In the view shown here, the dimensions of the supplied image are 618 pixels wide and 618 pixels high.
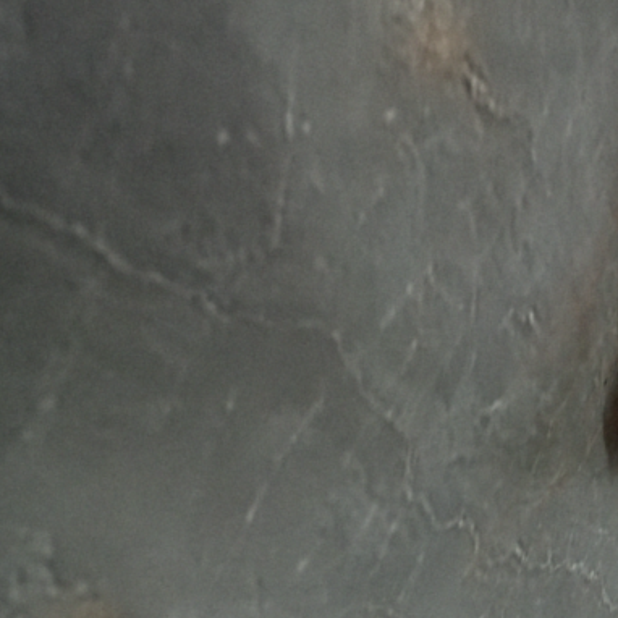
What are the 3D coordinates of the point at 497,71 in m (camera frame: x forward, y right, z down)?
(0.166, 0.032, -0.041)

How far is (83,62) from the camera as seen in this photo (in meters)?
0.104

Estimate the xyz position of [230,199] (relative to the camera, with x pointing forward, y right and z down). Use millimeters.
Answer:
(126, -10, -14)

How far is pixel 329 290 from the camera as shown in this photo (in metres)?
0.147

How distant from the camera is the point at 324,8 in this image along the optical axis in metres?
0.130

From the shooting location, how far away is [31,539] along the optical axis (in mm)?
117

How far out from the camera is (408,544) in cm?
18.7

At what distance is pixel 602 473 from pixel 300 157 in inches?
6.29

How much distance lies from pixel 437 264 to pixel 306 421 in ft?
0.123

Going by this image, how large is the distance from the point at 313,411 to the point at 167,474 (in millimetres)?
29

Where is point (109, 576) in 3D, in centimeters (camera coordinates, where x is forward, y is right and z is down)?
(12.8, -2.6, 3.5)

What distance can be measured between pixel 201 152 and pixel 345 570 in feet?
0.281

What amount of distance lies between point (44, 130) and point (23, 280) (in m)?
0.016

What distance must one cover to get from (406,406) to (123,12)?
9.1 centimetres

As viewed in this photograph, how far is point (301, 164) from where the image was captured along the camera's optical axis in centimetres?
13.5

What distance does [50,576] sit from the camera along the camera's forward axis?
0.396 ft

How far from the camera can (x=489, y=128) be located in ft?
0.554

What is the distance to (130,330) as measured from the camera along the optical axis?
11.9 cm
